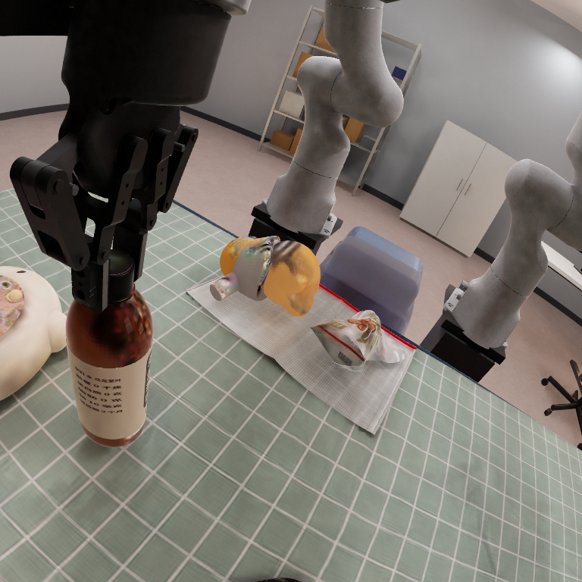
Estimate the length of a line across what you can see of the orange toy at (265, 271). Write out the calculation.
Physical size ≈ 15.5 cm
Edges: (219, 262), (319, 283)
Size in the image = √((319 - 219)² + (283 - 262)²) = 102 px
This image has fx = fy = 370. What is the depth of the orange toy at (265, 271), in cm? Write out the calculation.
Distance from the camera = focal length · physical size / size in the image = 370 · 15.5 / 102 = 56.2 cm
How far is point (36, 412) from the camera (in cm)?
31.9
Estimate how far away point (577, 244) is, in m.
0.557
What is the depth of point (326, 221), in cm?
91.1
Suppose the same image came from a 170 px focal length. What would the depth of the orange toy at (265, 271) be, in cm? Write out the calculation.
Distance from the camera = focal length · physical size / size in the image = 170 · 15.5 / 102 = 25.8 cm
